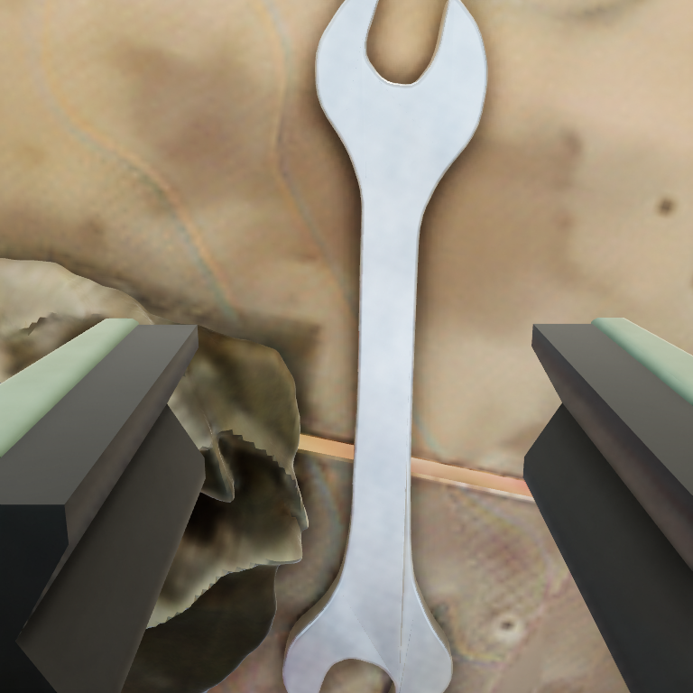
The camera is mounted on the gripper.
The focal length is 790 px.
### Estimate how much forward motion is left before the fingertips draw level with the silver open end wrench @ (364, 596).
about 2.0 inches

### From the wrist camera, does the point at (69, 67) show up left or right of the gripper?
left

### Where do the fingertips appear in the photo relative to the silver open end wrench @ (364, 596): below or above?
above

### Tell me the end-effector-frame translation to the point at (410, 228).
right: 0.4 inches, up: 0.6 inches and forward: 2.0 inches

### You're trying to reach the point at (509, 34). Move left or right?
right

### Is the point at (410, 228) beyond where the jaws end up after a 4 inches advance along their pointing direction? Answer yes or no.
no

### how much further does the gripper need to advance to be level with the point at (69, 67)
about 2.2 inches

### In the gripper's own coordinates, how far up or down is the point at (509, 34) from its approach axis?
up: 2.0 inches

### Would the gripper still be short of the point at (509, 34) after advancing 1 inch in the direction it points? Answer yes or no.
yes

